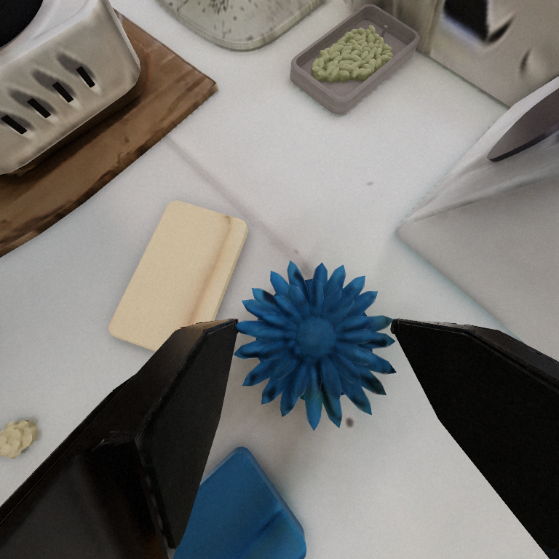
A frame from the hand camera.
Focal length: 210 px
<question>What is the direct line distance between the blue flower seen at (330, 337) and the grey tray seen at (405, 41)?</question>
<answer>Roughly 0.256 meters.</answer>
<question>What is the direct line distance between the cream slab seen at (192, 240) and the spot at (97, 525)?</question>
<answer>Roughly 0.121 meters.</answer>
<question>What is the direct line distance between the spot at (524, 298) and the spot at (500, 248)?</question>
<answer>Roughly 0.034 meters.</answer>
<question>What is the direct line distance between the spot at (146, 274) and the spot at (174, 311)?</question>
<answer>Roughly 0.029 meters.</answer>
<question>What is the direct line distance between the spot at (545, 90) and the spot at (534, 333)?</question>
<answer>Roughly 0.146 meters.</answer>
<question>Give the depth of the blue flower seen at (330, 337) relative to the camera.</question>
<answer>0.071 meters or so.</answer>
